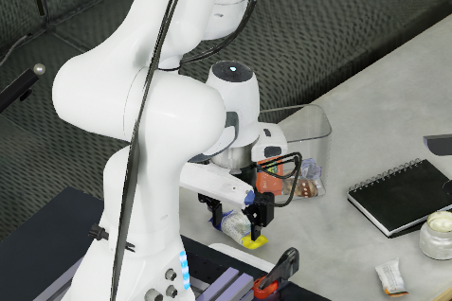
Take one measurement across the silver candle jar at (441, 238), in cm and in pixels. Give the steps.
Real span ≈ 9.2 cm
Opposite edges: (441, 211), (441, 261)
Span in the image = 261 - 211 = 50 px
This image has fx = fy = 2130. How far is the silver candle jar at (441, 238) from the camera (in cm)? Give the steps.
Depth = focal length · real span / span in the image = 2130 · 9.2 / 50 = 391.9 cm
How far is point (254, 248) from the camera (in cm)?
383.8
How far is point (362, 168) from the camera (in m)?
4.033
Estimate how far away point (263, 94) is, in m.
4.329
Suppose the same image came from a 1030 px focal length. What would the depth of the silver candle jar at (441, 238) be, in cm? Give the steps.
Depth = focal length · real span / span in the image = 1030 · 9.2 / 50 = 189.5 cm
